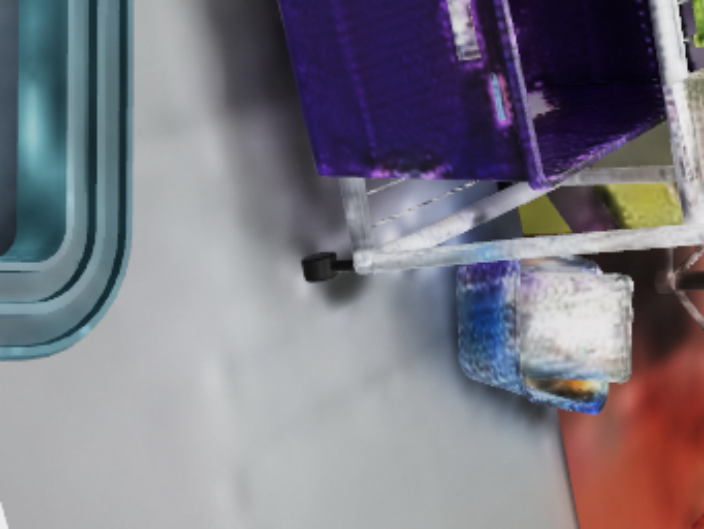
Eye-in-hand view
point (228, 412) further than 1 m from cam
Yes.
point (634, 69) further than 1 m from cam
Yes.
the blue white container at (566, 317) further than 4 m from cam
No.
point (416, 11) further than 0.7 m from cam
Yes.
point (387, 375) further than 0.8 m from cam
Yes.
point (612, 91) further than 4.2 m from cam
No.
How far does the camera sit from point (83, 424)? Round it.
Around 1.5 m.
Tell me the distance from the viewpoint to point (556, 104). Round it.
Around 1.8 m.
